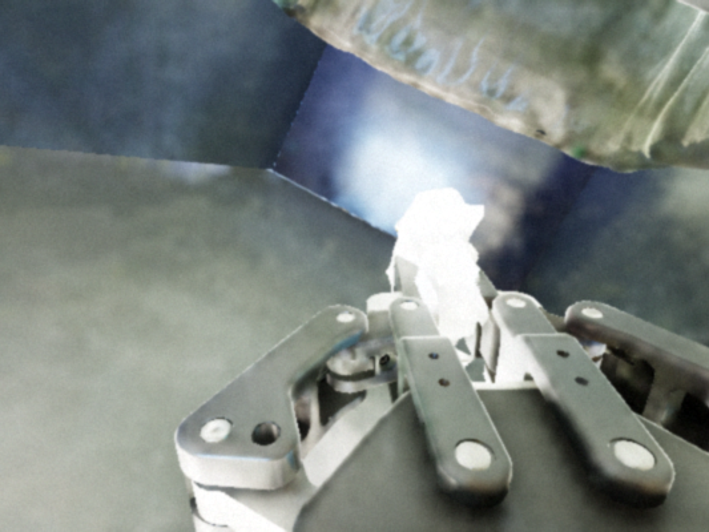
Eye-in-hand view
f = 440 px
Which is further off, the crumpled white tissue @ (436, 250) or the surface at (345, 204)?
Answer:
The surface at (345, 204)
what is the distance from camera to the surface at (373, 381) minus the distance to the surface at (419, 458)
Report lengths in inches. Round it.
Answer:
2 inches
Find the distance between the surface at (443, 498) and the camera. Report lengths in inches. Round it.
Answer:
3 inches
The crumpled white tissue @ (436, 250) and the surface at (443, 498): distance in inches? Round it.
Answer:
3 inches
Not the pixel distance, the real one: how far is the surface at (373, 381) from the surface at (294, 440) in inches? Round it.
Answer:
2 inches
